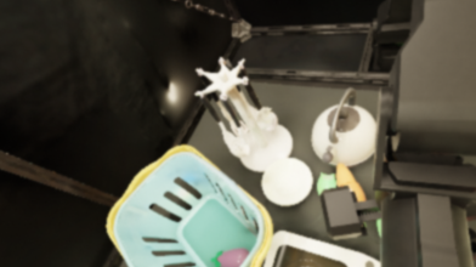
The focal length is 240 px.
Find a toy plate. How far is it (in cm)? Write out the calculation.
Pixel: (285, 187)
Opposite edges: (262, 181), (312, 181)
Span in pixels = 312 - 262 = 50 px
Real span: about 9.8 cm
Depth = focal length * real span / span in pixels = 240 * 9.8 / 50 = 47.0 cm
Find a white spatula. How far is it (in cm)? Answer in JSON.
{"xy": [234, 148], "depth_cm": 49.3}
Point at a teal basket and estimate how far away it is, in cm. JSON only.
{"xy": [125, 220], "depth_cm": 40.6}
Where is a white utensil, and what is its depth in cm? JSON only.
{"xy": [244, 138], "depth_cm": 43.1}
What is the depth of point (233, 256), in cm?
40.0
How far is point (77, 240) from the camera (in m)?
0.43
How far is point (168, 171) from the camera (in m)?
0.44
